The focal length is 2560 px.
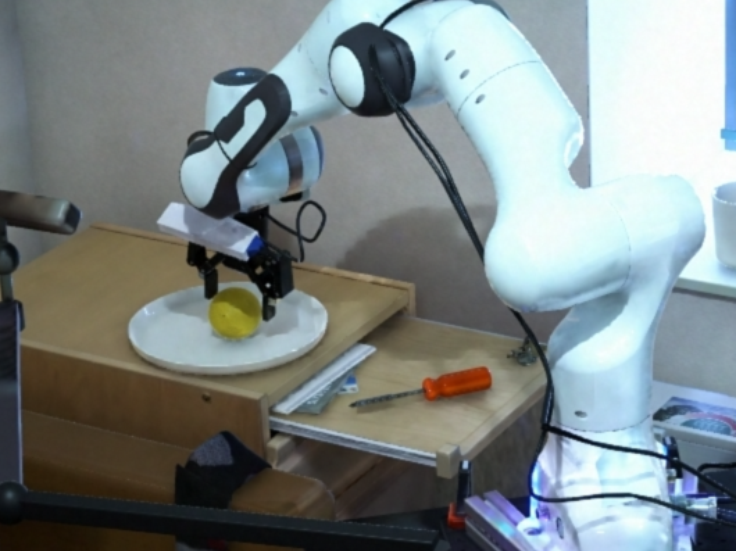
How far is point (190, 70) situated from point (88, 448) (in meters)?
0.731

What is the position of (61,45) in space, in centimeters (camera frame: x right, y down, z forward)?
(-45.8, -34.5, 382.9)

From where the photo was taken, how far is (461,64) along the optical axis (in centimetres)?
267.2

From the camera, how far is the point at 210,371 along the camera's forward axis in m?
3.278

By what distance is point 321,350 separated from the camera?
10.989 ft

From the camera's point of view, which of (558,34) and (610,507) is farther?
(558,34)

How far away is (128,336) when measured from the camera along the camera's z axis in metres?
3.416

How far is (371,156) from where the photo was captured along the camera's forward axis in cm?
360.9

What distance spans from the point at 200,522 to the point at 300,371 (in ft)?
3.670

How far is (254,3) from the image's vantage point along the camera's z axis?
3.616 meters

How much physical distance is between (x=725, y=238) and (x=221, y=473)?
2.543 feet

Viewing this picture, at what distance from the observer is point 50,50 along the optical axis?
12.612ft

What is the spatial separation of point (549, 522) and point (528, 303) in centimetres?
28.4

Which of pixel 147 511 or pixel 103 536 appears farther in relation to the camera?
pixel 103 536

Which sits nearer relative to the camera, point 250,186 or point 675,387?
point 250,186

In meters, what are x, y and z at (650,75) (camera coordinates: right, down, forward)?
(0.392, -0.277, 3.548)

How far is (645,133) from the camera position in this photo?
356.4cm
